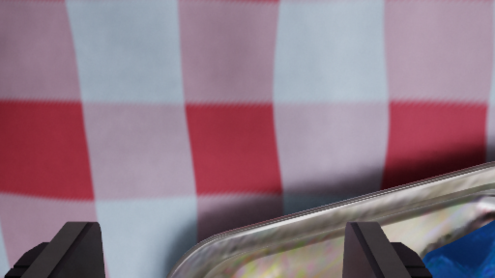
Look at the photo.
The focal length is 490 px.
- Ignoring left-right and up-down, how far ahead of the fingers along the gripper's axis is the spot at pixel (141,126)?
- It's 96 millimetres.
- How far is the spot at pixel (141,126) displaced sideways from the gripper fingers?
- 39 millimetres to the left, roughly.
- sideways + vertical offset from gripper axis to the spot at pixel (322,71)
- 37 millimetres to the right and 32 millimetres up to line up with the spot at pixel (322,71).
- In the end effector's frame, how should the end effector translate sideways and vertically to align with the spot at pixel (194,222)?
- Aligning the claw with the spot at pixel (194,222) in the end effector's frame takes 18 millimetres to the left and 36 millimetres down.
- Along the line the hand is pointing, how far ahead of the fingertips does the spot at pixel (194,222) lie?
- Something like 96 millimetres.
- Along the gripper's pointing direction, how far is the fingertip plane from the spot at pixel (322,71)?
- Looks like 96 millimetres.
